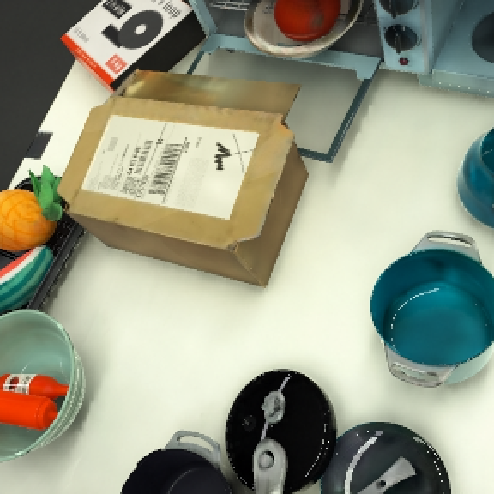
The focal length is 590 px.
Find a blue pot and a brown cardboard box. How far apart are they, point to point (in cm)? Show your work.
Blue pot: pixel (426, 297), depth ≈ 61.8 cm
Brown cardboard box: pixel (230, 201), depth ≈ 61.3 cm
Difference across the image ≈ 22.6 cm
Depth difference = 61.8 - 61.3 = 0.5 cm
Straight-line distance = √(difference across the image² + depth difference²) = √(22.6² + 0.5²) = 22.6 cm
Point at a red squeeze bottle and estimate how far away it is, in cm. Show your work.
Position in the image: (40, 410)
Opposite edges: (11, 425), (17, 393)
Size in pixels = √((17 - 11)² + (425 - 393)²) = 33 px
Real size ≈ 3.5 cm
Depth = focal length × real size / size in pixels = 590 × 3.5 / 33 = 62.6 cm
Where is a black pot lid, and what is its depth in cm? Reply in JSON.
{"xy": [294, 439], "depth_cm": 56.7}
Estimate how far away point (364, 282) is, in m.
0.650
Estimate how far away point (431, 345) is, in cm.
59.6
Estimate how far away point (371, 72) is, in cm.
70.1
